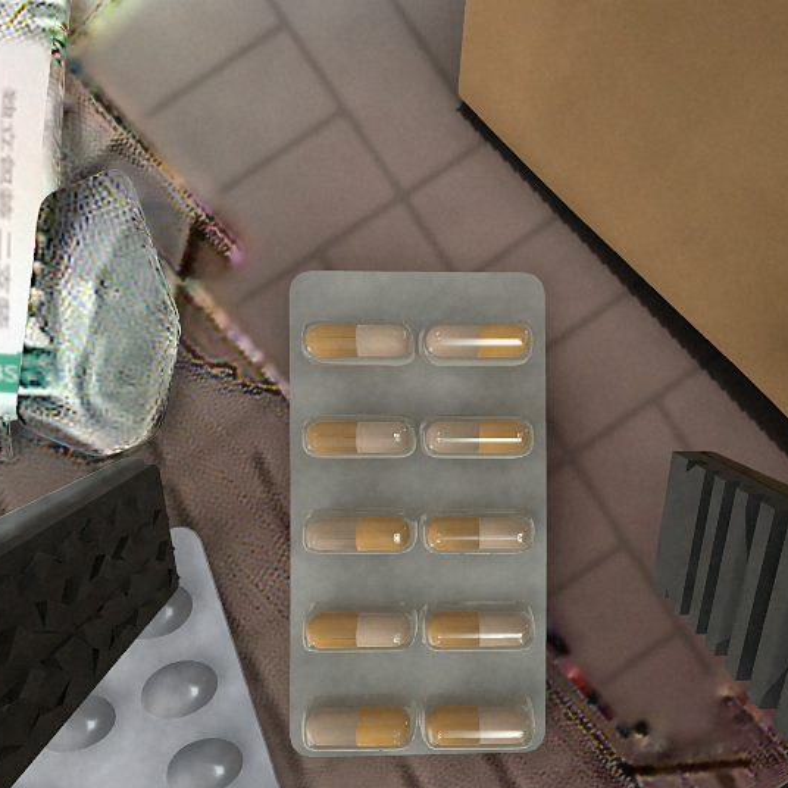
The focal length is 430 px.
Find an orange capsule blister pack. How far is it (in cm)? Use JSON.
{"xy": [428, 674], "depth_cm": 9.2}
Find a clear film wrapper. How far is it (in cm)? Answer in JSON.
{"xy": [97, 287], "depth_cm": 8.8}
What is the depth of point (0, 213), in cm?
8.9
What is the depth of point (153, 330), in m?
0.090
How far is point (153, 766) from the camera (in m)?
0.091
